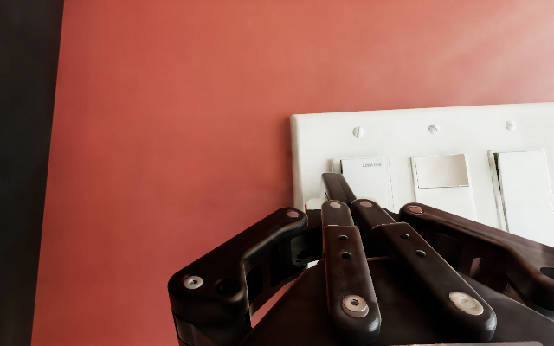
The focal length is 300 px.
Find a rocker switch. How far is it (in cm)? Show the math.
Position in the image: (427, 177)
Opposite edges: (440, 156), (443, 186)
Span in pixels = √((443 - 440)² + (186 - 156)²) = 30 px
Actual span ≈ 1.8 cm
Distance = focal length × actual span / span in pixels = 300 × 1.8 / 30 = 18.0 cm
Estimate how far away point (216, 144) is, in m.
0.19
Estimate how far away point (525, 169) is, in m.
0.17
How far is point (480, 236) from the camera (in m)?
0.10
